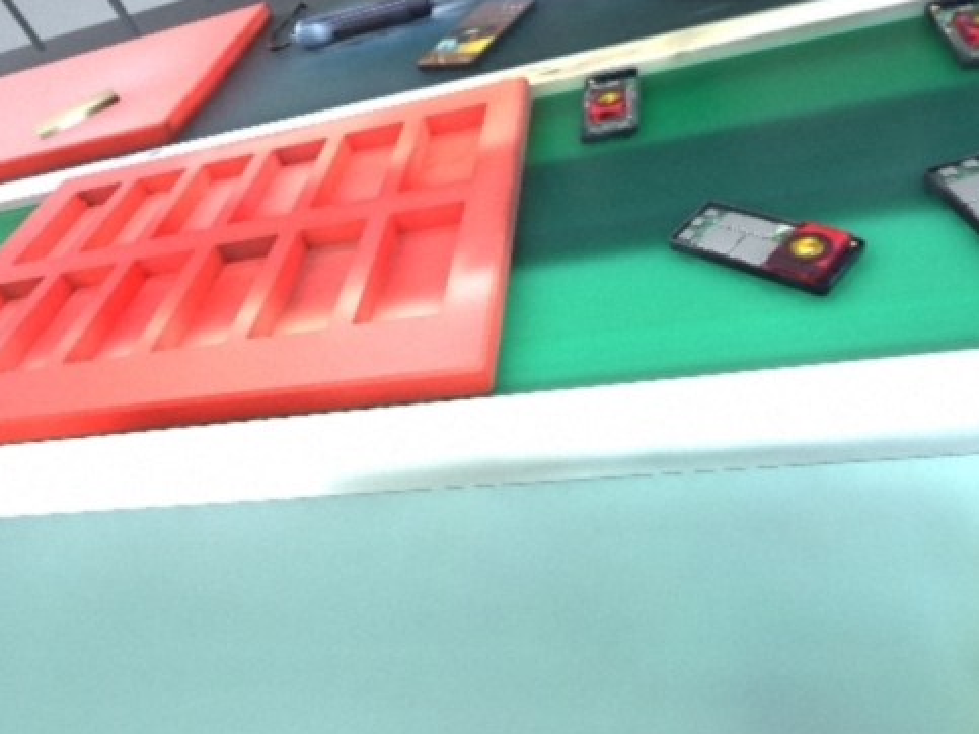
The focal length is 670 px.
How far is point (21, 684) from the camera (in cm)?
35.0
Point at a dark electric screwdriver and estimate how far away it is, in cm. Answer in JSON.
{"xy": [349, 19], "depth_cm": 85.6}
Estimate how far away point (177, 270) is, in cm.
60.5
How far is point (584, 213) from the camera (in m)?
0.511
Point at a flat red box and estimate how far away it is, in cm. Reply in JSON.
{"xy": [140, 80], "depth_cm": 93.0}
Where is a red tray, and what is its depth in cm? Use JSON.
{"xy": [132, 341], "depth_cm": 55.0}
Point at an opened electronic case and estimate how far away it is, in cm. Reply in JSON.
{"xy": [722, 238], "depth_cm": 43.9}
